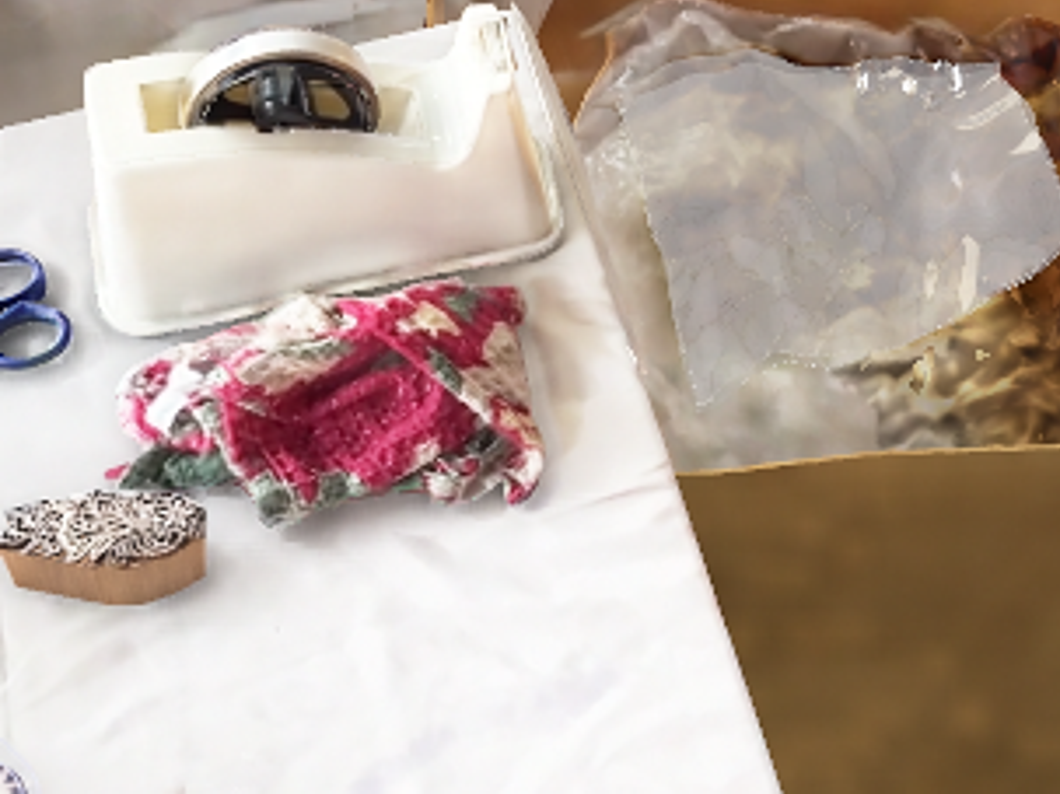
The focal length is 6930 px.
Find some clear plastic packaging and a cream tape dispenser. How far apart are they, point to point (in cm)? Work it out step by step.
Clear plastic packaging: at (785, 194), depth ≈ 356.0 cm
Cream tape dispenser: at (362, 159), depth ≈ 318.5 cm
Offset in the image plane ≈ 17.9 cm
Depth offset = 356.0 − 318.5 = 37.5 cm
Distance = √(offset in the image plane² + depth offset²) = √(17.9² + 37.5²) = 41.6 cm
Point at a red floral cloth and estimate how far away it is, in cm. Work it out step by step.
Pixel: (348, 431)
Edges: (119, 424), (527, 387)
Apparent size = √((527 − 119)² + (424 − 387)²) = 410 px
Actual size ≈ 19.0 cm
Distance from the camera = focal length × actual size ÷ apparent size = 6930 × 19.0 ÷ 410 = 321.1 cm
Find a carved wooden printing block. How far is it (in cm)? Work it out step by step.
Pixel: (159, 536)
Edges: (103, 490), (103, 604)
Apparent size = 604 − 490 = 114 px
Actual size ≈ 5.1 cm
Distance from the camera = focal length × actual size ÷ apparent size = 6930 × 5.1 ÷ 114 = 310.0 cm
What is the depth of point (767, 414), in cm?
357.8
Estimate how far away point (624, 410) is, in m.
3.180
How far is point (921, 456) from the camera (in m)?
3.392
